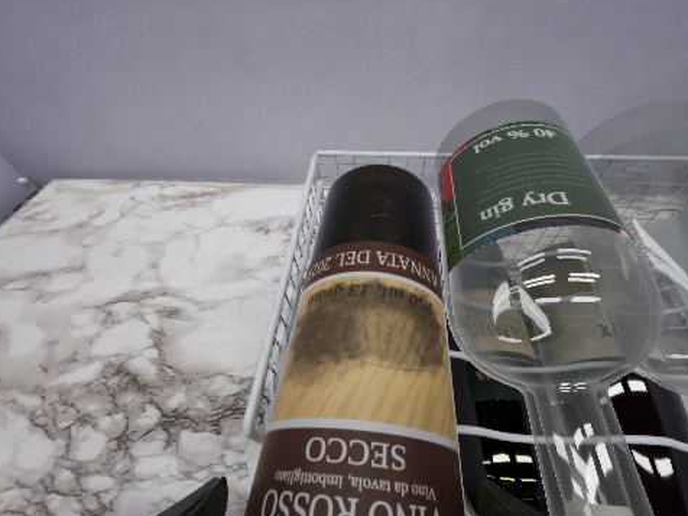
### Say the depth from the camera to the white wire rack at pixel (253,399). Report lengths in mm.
127 millimetres

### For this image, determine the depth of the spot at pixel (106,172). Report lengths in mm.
495 millimetres

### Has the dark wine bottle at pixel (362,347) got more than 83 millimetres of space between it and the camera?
yes

